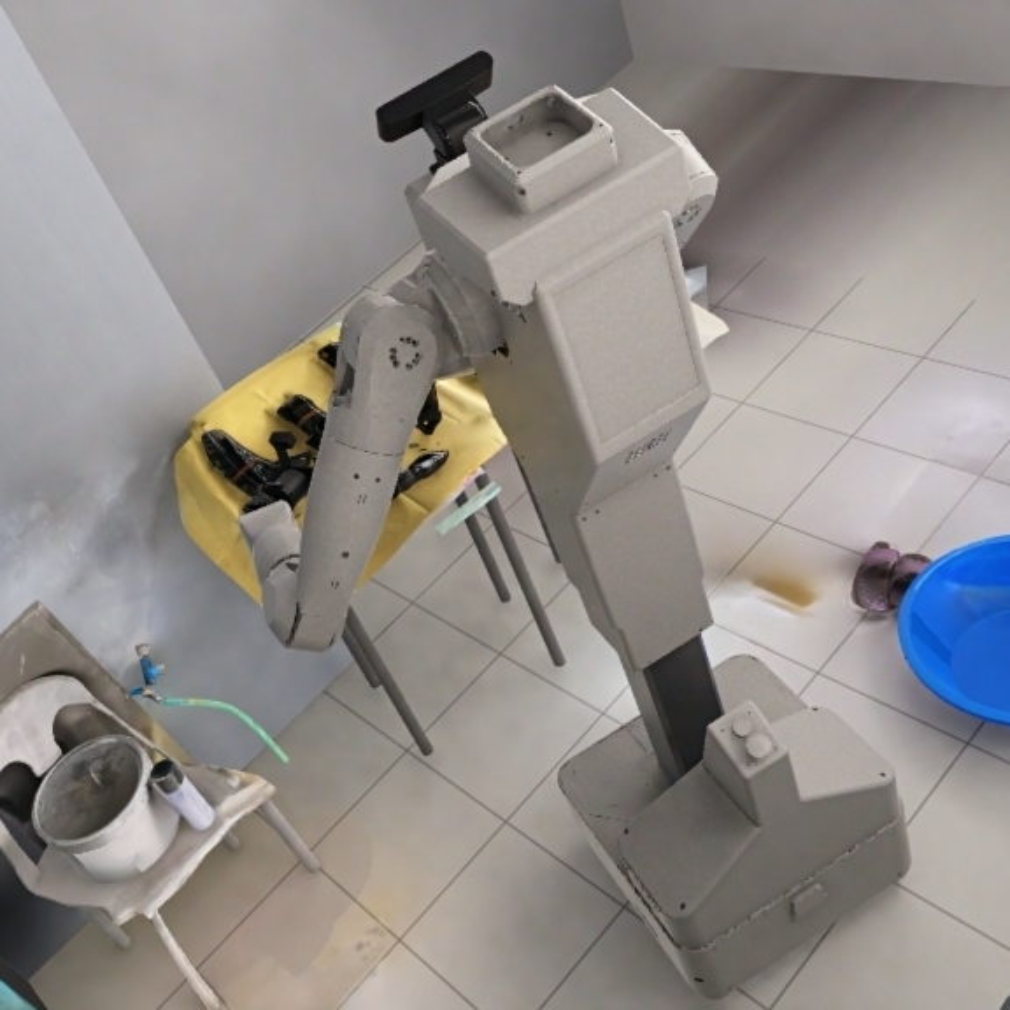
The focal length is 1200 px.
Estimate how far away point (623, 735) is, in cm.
249.3
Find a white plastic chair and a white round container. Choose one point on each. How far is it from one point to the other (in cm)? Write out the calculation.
White plastic chair: at (227, 798), depth ≈ 260.5 cm
White round container: at (158, 826), depth ≈ 253.6 cm
Gap across the image ≈ 14.1 cm
Depth gap = 260.5 - 253.6 = 6.9 cm
Distance = sqrt(gap across the image^2 + depth gap^2) = sqrt(14.1^2 + 6.9^2) = 15.7 cm
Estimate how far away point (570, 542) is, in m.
1.871
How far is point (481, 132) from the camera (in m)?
1.362
